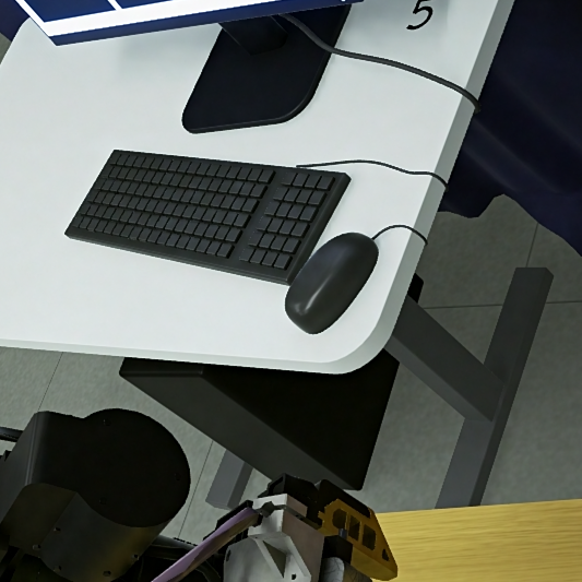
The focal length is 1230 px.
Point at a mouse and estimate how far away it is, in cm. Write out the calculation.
Position in the image: (346, 278)
Opposite edges: (296, 326), (364, 234)
Size in pixels = sqrt((364 - 296)**2 + (326 - 234)**2) = 114 px
Real size ~ 11.3 cm
Depth = focal length * real size / size in pixels = 1230 * 11.3 / 114 = 121.9 cm
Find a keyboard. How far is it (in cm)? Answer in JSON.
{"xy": [127, 199], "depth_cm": 153.9}
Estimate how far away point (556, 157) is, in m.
1.986
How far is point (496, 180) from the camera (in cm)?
218.8
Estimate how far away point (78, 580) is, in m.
0.543
